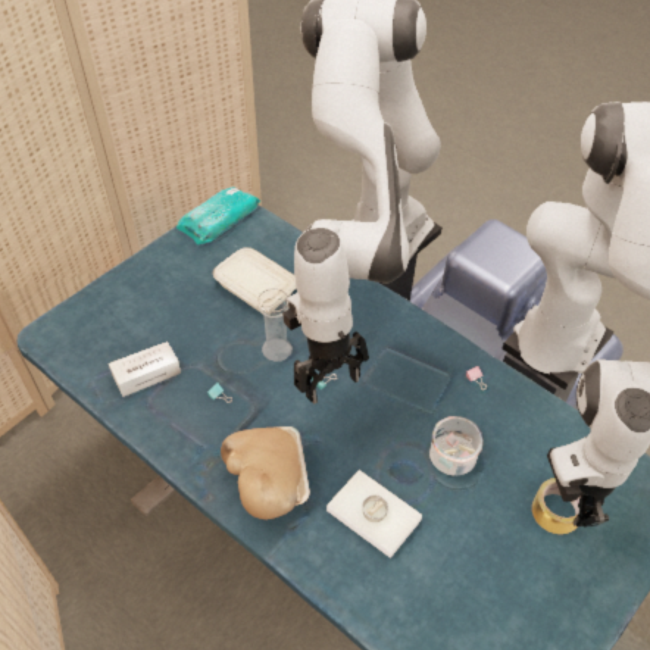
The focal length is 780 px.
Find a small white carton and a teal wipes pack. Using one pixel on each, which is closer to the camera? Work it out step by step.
Small white carton: pixel (138, 371), depth ≈ 164.7 cm
Teal wipes pack: pixel (203, 215), depth ≈ 192.4 cm
Comparison: 164.7 < 192.4
Closer: small white carton
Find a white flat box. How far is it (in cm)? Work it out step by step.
Position in the image: (390, 527)
Opposite edges: (341, 488), (407, 537)
Apparent size = √((407 - 341)² + (537 - 488)²) = 82 px
Physical size ≈ 15.9 cm
Distance = focal length · physical size / apparent size = 780 · 15.9 / 82 = 151.2 cm
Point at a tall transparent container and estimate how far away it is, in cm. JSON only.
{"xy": [271, 299], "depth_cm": 165.1}
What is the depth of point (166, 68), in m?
2.148
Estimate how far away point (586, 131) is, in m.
1.180
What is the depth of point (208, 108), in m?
2.328
